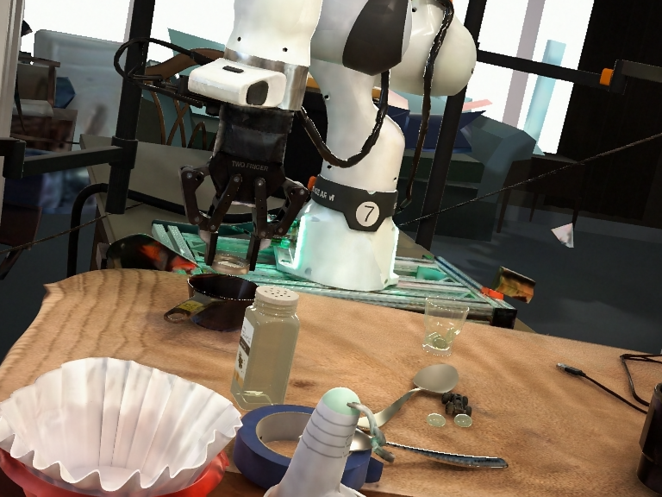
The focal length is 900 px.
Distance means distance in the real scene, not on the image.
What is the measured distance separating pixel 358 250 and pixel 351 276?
0.122 feet

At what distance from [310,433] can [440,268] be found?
37.95 inches

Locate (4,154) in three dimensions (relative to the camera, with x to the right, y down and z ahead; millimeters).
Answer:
(-443, -127, 1251)

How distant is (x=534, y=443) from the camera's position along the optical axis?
2.797 feet

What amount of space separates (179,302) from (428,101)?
437mm

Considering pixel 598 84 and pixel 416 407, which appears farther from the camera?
pixel 598 84

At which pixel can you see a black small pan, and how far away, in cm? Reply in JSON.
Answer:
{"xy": [215, 309], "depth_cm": 95.6}

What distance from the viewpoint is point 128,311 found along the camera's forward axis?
0.976m

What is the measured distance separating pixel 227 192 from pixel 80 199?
82.4 cm

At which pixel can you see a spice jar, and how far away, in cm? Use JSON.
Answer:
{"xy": [271, 363], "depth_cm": 78.9}

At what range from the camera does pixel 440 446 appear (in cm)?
80.6

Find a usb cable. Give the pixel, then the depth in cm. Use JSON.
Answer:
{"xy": [635, 396], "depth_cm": 102.9}

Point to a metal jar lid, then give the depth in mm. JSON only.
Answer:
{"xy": [221, 262], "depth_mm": 998}

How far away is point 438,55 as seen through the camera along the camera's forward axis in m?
1.205

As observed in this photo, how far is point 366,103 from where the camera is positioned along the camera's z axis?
3.992ft

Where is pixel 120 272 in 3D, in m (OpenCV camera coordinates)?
(-0.253, 0.029, 1.100)

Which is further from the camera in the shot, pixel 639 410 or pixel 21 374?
pixel 639 410

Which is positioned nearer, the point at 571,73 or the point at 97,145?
the point at 571,73

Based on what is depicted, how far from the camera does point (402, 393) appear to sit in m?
0.907

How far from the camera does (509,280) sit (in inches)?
54.00

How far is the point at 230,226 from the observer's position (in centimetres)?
131.3
